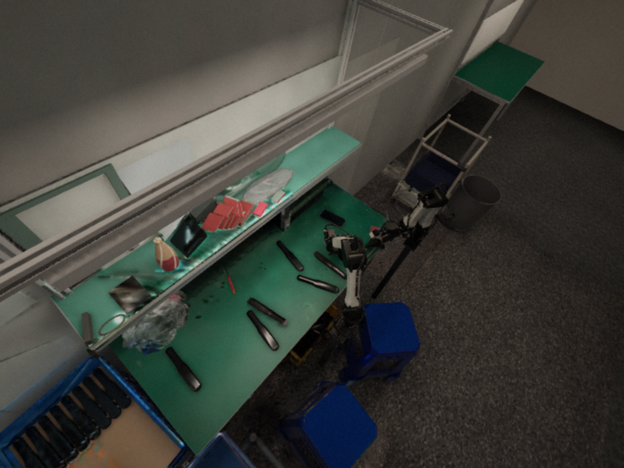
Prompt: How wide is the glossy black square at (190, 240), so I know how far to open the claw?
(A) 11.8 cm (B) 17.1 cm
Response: (A) 11.8 cm

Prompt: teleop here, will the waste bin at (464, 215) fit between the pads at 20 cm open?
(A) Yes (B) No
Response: (B) No

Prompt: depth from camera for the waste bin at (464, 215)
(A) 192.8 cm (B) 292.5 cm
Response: (B) 292.5 cm

